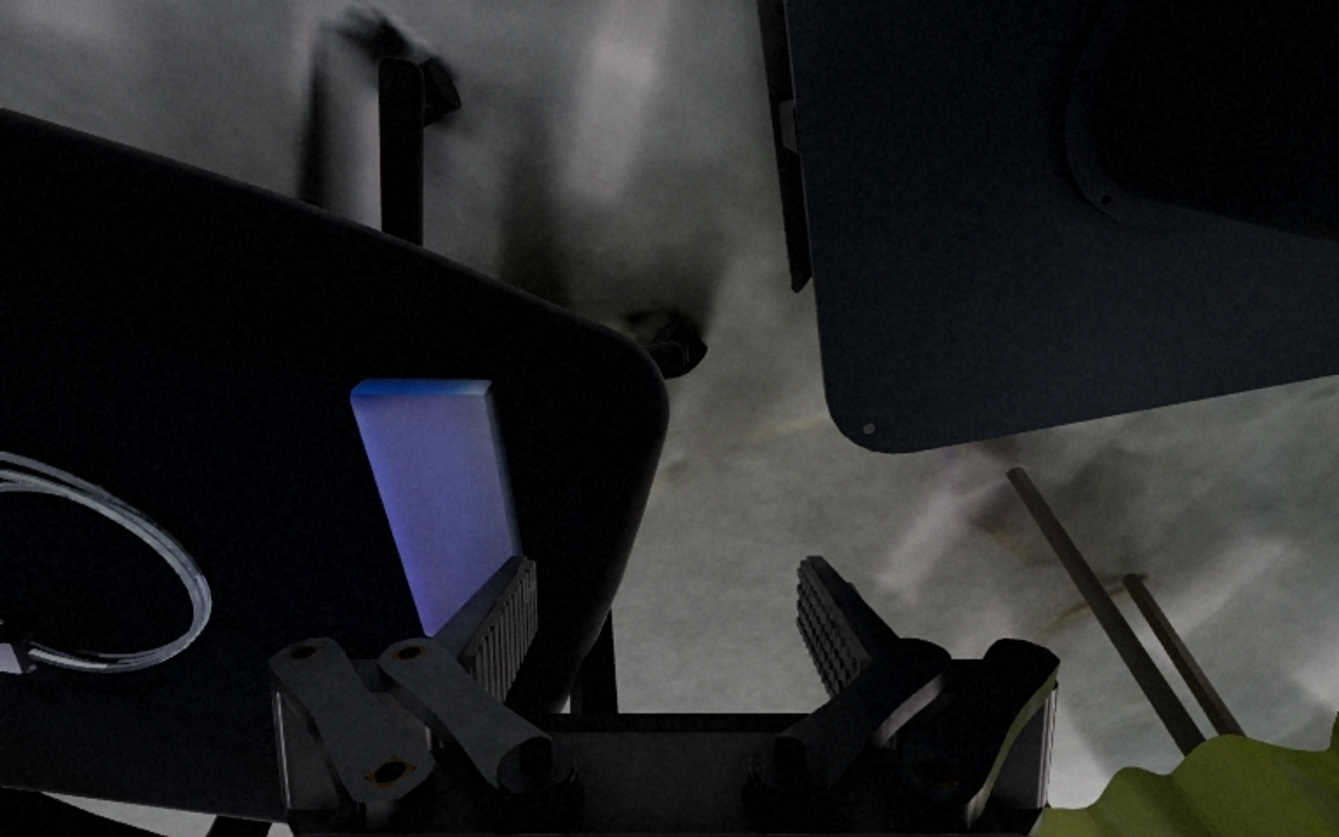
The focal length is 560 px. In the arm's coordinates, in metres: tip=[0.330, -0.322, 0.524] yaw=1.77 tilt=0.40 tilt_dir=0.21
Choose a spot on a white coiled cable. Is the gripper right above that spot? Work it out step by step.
White coiled cable: at (20, 644)
Going straight down, the gripper lands at: (667, 219)
Error right in the image: about -0.358 m
Error up in the image: about -0.131 m
Image right, in the arm's axes = (cos(yaw), sin(yaw)) = (cos(1.77), sin(1.77)) = (-0.198, 0.980)
Image up, in the arm's axes = (-sin(yaw), cos(yaw)) = (-0.980, -0.198)
Move = error right * image right + error up * image up = -0.358 * (-0.198, 0.980) + (-0.131) * (-0.980, -0.198) = (0.199, -0.325) m
New position = tip + move = (0.330, -0.322) + (0.199, -0.325) = (0.529, -0.647) m
Distance to move = sqrt(0.199^2 + (-0.325)^2) = 0.381 m
Lined up (within 0.02 m)? 0.381 >= 0.02, so no
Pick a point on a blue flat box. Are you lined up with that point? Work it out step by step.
Blue flat box: at (443, 508)
Going straight down, the gripper lands at: (667, 219)
Error right in the image: about -0.102 m
Error up in the image: about -0.030 m
Image right, in the arm's axes = (cos(yaw), sin(yaw)) = (cos(1.77), sin(1.77)) = (-0.198, 0.980)
Image up, in the arm's axes = (-sin(yaw), cos(yaw)) = (-0.980, -0.198)
Move = error right * image right + error up * image up = -0.102 * (-0.198, 0.980) + (-0.030) * (-0.980, -0.198) = (0.050, -0.094) m
New position = tip + move = (0.330, -0.322) + (0.050, -0.094) = (0.380, -0.416) m
Distance to move = sqrt(0.050^2 + (-0.094)^2) = 0.106 m
Lined up (within 0.02 m)? 0.106 >= 0.02, so no
